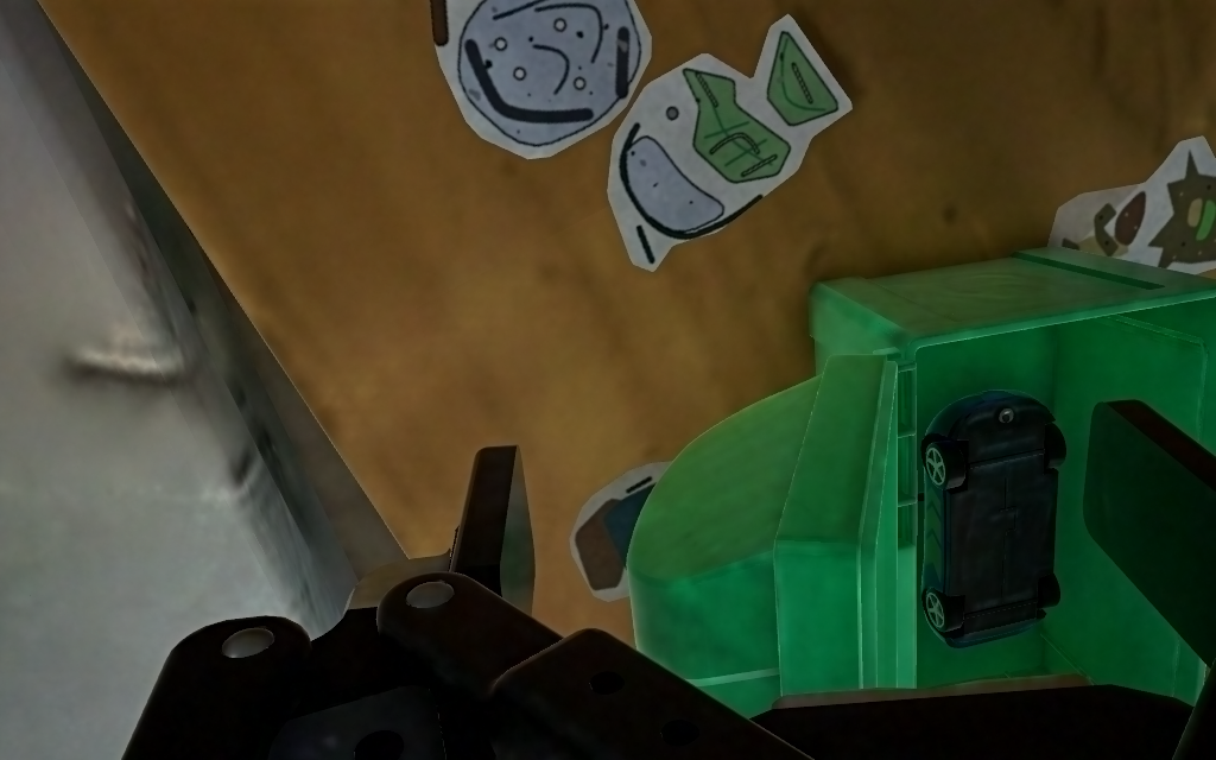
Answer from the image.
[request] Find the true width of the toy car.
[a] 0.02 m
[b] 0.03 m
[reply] [b]
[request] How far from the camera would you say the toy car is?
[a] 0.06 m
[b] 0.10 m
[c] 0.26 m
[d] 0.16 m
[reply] [c]
